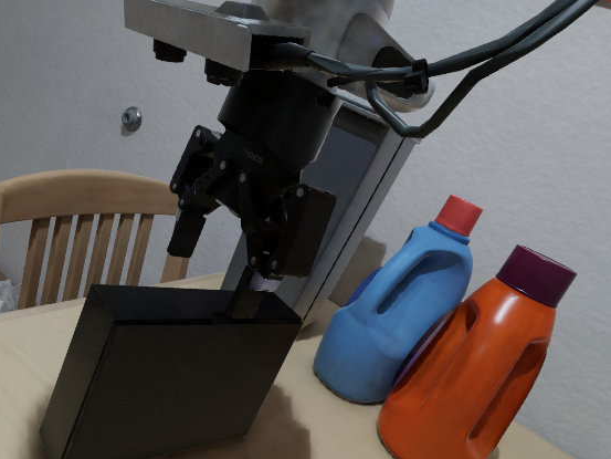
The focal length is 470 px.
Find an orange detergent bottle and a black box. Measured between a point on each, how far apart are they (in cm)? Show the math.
Orange detergent bottle: pixel (448, 399), depth ≈ 52.6 cm
Black box: pixel (157, 373), depth ≈ 35.8 cm
Gap across the image ≈ 29.9 cm
Depth gap = 52.6 − 35.8 = 16.8 cm
Total distance = √(gap across the image² + depth gap²) = √(29.9² + 16.8²) = 34.3 cm
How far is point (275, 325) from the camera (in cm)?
42.0
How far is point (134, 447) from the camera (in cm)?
38.5
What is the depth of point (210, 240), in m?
1.14
